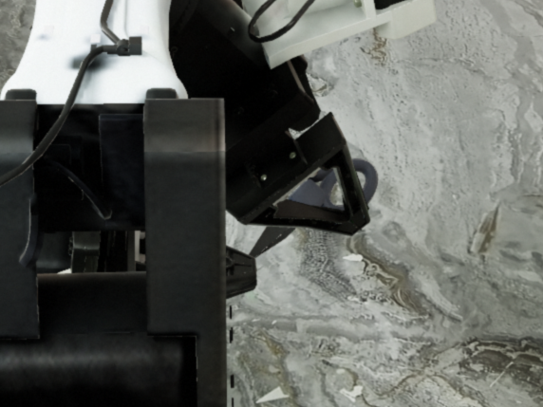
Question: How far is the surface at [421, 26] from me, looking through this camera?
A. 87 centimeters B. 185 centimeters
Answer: A

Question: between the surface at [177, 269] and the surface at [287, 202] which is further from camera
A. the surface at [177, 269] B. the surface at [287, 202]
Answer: B

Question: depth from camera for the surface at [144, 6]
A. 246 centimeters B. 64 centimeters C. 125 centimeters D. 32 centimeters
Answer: B

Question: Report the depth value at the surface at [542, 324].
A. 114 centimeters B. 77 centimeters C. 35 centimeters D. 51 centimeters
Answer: A

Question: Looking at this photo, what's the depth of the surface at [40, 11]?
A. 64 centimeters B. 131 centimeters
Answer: A

